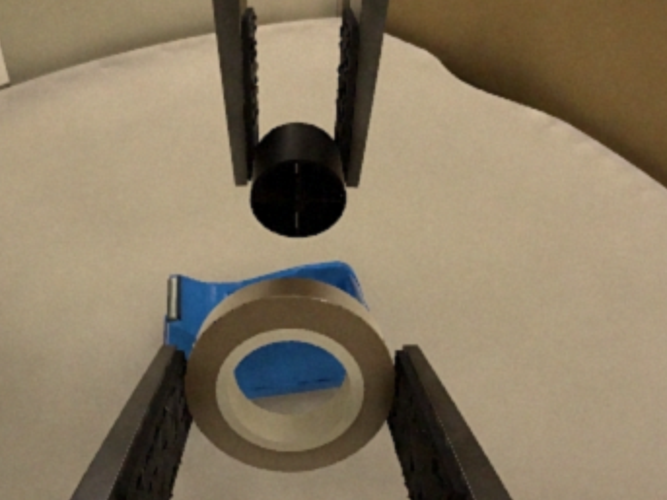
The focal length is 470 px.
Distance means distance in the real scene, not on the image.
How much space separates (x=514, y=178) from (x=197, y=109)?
302mm

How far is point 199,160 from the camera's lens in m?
0.362

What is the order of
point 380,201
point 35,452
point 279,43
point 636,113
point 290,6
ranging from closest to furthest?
point 35,452 → point 380,201 → point 636,113 → point 279,43 → point 290,6

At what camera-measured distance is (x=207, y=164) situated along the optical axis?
0.358 metres

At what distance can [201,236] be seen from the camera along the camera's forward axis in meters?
0.291

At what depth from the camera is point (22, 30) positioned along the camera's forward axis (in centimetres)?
48.3

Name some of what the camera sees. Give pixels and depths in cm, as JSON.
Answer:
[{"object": "tan tape roll", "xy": [226, 333], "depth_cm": 10.3}, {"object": "black spindle core", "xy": [298, 205], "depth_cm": 12.7}]

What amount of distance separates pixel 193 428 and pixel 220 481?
0.029 meters

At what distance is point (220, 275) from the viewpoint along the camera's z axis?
26.6cm

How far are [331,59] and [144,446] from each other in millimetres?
573

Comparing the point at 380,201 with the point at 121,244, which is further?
the point at 380,201

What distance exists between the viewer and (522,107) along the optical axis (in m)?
0.508

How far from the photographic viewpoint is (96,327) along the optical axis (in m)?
0.229

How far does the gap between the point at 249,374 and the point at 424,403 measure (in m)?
0.122

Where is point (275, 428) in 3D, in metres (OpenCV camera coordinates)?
(-0.015, 0.047, 0.117)

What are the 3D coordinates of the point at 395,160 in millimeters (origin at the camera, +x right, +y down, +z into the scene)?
(51, -74, 380)

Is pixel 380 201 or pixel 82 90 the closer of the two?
pixel 380 201

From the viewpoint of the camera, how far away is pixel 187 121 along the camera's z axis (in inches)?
16.40
